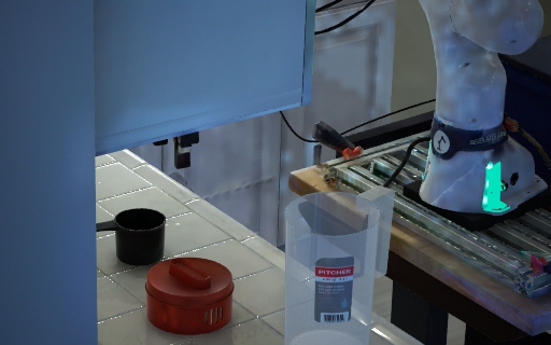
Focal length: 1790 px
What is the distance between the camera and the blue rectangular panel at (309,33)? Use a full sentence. From the lens, the blue rectangular panel at (309,33) is about 1.94 m away.
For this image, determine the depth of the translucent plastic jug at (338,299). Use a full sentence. From the lens, the translucent plastic jug at (338,299) is about 2.33 m away.
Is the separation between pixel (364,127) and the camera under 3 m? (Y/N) N.
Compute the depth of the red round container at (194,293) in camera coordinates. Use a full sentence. In camera coordinates, the red round container at (194,293) has a depth of 2.44 m.
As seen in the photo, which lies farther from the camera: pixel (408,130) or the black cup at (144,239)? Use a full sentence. Between pixel (408,130) and the black cup at (144,239), the object deeper in the scene is pixel (408,130).
